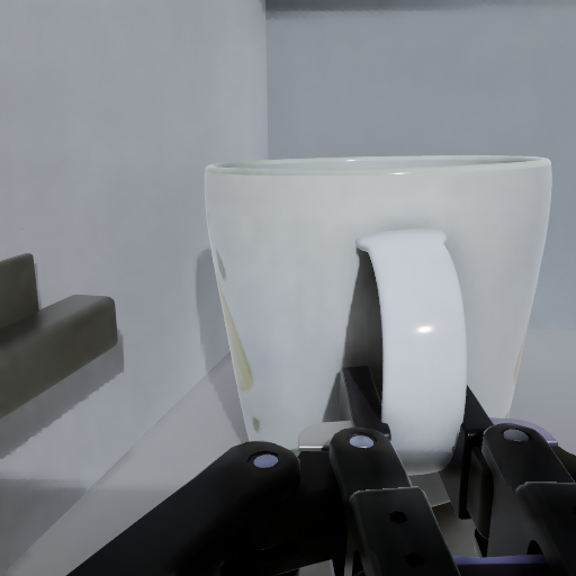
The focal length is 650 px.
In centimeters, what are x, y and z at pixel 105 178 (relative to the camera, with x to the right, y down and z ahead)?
(-5.9, -3.5, 21.0)

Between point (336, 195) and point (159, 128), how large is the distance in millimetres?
113

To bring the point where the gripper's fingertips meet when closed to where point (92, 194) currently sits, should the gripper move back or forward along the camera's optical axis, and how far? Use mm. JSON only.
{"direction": "forward", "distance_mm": 33}

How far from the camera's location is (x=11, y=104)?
6.50 inches

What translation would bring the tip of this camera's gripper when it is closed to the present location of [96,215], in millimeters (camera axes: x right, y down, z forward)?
(-89, -53, 35)

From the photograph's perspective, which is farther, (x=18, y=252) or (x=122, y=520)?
(x=122, y=520)

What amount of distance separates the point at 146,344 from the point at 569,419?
167 millimetres

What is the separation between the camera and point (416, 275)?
0.138 m

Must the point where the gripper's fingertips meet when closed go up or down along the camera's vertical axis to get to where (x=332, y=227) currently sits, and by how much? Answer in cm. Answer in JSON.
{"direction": "up", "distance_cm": 4.5}

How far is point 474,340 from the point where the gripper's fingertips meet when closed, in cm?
2.7

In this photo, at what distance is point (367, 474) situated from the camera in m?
0.114

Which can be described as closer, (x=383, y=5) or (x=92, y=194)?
(x=92, y=194)

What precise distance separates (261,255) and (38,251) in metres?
0.062

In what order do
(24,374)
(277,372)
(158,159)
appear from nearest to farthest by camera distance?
(24,374) → (277,372) → (158,159)

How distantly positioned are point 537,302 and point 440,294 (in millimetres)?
254

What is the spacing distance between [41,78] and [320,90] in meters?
0.216

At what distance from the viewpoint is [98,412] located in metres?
0.214

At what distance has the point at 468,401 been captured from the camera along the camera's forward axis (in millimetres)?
146

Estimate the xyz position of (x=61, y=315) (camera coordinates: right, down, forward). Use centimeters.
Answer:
(-6.0, 0.7, 17.2)

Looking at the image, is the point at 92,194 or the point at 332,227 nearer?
the point at 332,227

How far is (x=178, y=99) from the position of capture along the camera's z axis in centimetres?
26.0

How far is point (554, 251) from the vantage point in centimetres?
35.5

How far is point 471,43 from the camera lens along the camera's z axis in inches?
13.42

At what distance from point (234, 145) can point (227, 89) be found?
0.028 meters

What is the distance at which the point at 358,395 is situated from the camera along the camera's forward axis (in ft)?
0.490

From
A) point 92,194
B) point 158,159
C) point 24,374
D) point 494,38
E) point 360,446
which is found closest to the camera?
point 360,446

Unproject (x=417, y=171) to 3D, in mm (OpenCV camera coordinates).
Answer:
(31, -28, 155)
